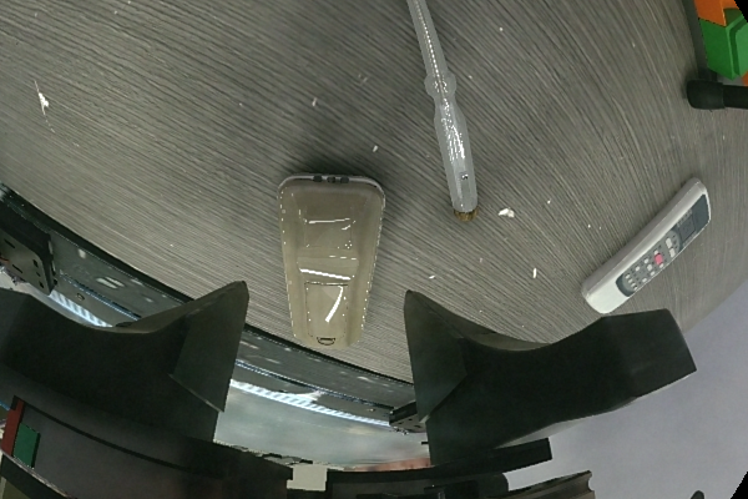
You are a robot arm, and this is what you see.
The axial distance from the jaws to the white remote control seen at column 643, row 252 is twenty millimetres.
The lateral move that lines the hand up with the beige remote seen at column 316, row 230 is four millimetres left.
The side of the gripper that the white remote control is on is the right.
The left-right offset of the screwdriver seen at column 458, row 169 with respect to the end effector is fifty-eight millimetres right.
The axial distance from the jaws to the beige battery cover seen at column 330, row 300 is fourteen millimetres.
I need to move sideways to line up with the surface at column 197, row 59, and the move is fifty-five millimetres left.
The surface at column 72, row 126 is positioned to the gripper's left.
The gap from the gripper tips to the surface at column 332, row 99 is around eighty millimetres.
